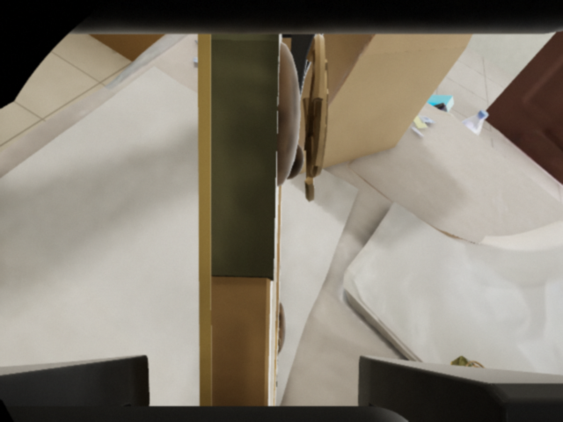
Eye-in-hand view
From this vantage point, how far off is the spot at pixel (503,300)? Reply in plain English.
69.2cm or so.
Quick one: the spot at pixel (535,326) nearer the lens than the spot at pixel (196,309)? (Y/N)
N
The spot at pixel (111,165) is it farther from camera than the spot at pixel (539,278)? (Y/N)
N
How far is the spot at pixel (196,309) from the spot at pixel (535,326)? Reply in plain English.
Estimated: 44.3cm.
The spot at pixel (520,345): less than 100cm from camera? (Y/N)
Y
